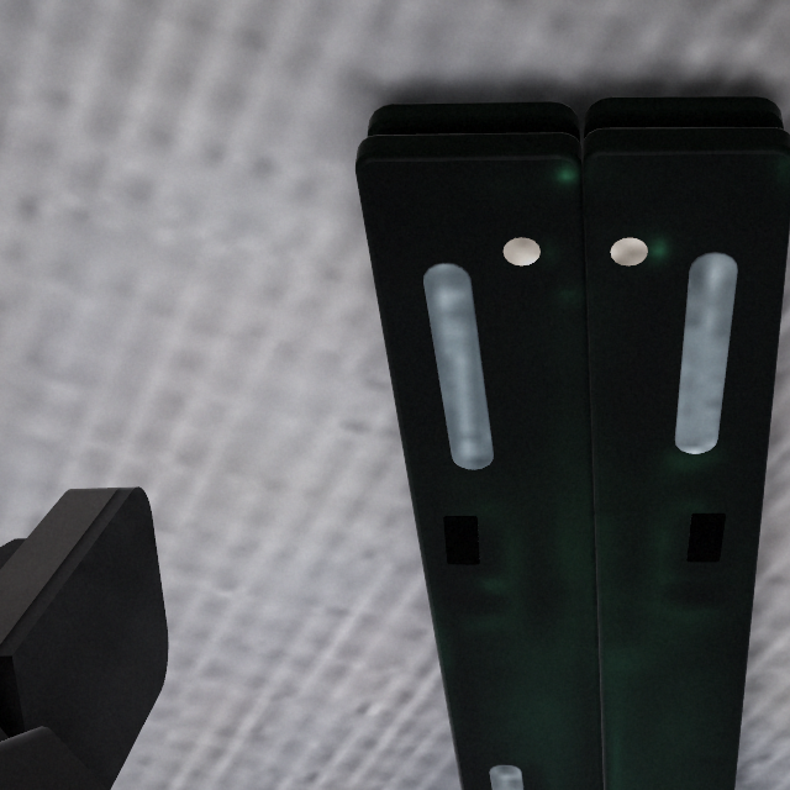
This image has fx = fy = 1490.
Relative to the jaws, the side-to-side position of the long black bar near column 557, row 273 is 0.1 inches to the left.
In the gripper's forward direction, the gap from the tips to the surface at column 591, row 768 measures 5.5 inches.
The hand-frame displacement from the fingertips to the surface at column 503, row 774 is 0.5 inches to the left, 4.7 inches down and 5.5 inches forward.
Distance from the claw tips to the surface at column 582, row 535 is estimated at 4.4 inches.
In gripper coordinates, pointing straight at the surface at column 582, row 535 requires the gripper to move down.
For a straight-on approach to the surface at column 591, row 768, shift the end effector 0.2 inches to the right and 4.6 inches down.
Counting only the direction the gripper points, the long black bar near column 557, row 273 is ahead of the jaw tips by 2.9 inches.
